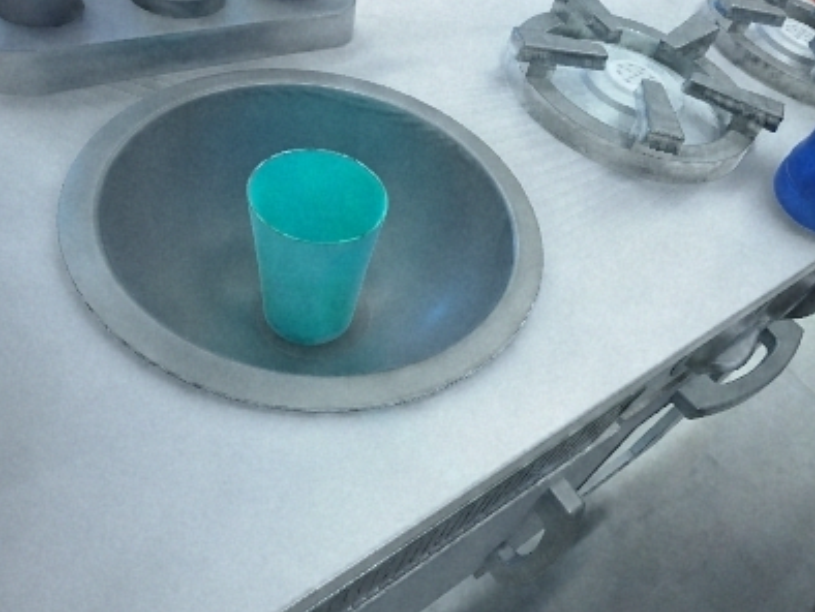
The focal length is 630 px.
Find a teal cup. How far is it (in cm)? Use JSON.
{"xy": [319, 205], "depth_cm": 25.2}
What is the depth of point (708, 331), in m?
0.235
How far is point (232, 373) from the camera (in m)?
0.174
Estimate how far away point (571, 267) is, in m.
0.238
